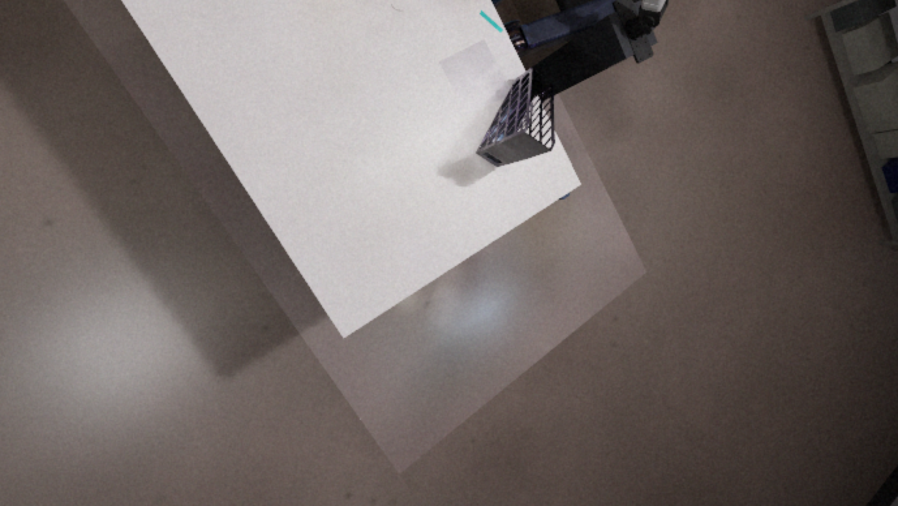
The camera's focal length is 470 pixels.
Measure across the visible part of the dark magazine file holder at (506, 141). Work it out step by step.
Physical span ≈ 25.6 cm
Opposite edges: (506, 164), (550, 82)
Span in the image = sqrt((550 - 506)^2 + (164 - 82)^2) = 93 px
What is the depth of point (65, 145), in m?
1.498
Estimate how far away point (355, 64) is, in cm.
111.9
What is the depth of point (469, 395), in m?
2.040
